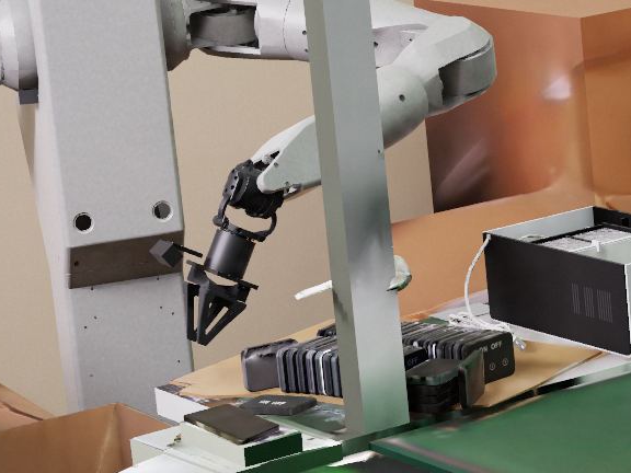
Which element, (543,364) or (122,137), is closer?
(543,364)

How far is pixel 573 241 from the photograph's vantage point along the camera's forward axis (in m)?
4.261

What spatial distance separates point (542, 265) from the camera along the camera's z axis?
4.175 meters

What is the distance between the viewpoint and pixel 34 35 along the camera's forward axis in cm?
439.0

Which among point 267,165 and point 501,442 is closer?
point 501,442

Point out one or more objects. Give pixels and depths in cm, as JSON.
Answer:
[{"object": "enclosure", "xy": [563, 276], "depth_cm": 413.6}, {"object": "brown cardboard sheet", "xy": [550, 366], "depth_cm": 402.9}, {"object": "black rounded rectangular slab", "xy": [438, 406], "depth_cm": 385.6}]

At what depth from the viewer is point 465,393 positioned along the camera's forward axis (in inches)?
151.50

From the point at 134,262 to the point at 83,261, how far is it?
0.080 metres

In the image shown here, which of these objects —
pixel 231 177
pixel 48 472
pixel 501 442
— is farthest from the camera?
pixel 48 472

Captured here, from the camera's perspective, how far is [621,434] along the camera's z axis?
374.0cm

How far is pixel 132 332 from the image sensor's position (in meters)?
4.527

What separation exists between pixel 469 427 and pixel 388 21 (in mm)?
770

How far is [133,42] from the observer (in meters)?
4.381

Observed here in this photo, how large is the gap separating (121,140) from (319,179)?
1.515ft

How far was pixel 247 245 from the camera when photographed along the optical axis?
158.30 inches

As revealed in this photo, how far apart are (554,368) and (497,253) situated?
0.987 ft

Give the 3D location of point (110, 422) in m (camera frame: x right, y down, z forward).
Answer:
(-0.302, 0.273, 4.377)

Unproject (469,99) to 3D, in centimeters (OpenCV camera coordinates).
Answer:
(22.1, -19.8, 427.8)
